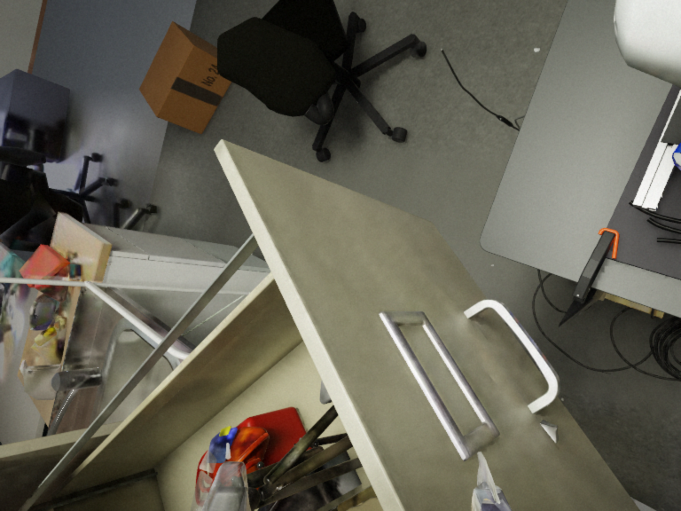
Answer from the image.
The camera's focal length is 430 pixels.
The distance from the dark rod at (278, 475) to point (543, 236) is 0.525 meters.
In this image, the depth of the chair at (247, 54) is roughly 1.317 meters.
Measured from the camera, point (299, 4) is 1.530 meters away.
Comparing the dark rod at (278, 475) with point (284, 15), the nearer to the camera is the dark rod at (278, 475).
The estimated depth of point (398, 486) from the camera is 0.172 meters.
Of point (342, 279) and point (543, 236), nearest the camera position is point (342, 279).
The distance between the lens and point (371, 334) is 0.235 meters.
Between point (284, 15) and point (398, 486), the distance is 1.726 meters.
